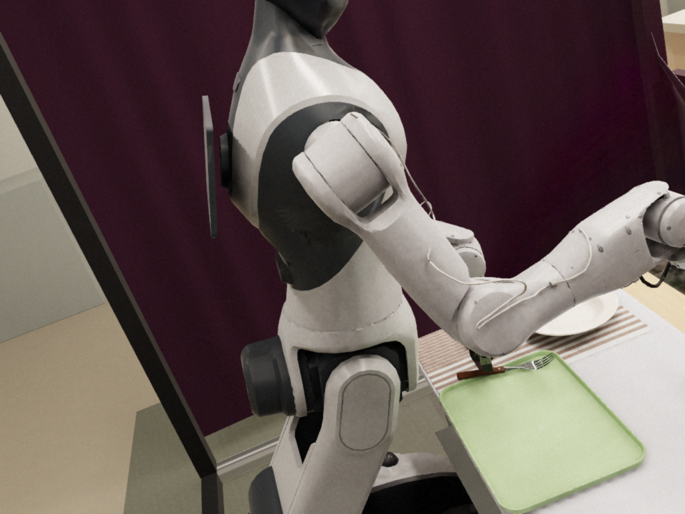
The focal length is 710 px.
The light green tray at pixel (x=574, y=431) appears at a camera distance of 127 centimetres.
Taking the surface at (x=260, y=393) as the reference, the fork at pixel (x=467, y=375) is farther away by 21 centimetres.
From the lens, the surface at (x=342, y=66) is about 109 centimetres away.
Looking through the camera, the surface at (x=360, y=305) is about 120 centimetres away.
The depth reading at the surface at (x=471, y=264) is 131 centimetres.
